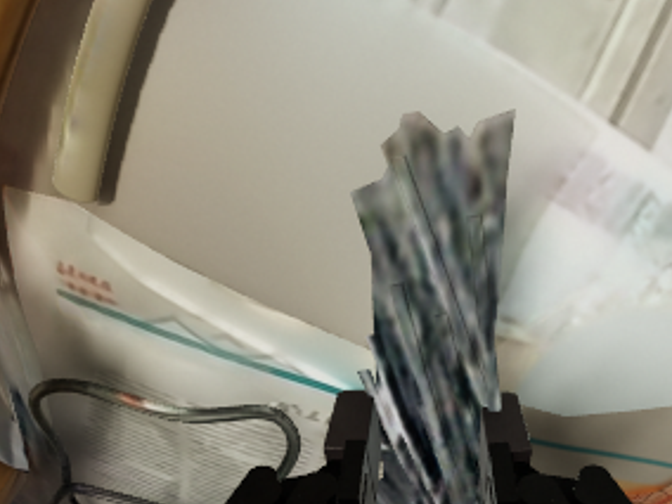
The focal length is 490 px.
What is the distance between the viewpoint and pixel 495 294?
3.26 inches

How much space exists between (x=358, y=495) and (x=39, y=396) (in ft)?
0.54

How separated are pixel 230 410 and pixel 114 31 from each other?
0.14 metres

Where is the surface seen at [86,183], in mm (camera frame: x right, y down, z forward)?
(-88, -23, 155)

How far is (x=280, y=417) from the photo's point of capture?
0.19m

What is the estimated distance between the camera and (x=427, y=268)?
0.09m

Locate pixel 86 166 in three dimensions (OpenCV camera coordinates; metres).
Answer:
(-0.086, -0.028, 0.151)

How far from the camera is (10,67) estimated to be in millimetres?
153

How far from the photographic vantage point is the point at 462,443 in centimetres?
9.9

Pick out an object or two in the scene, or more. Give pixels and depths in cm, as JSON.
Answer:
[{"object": "black power cord", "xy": [294, 453], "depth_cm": 19.5}]

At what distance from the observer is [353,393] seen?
0.328 ft

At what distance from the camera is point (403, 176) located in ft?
0.26

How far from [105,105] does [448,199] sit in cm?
12.0

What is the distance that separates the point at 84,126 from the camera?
0.14 metres

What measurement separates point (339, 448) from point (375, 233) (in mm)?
40
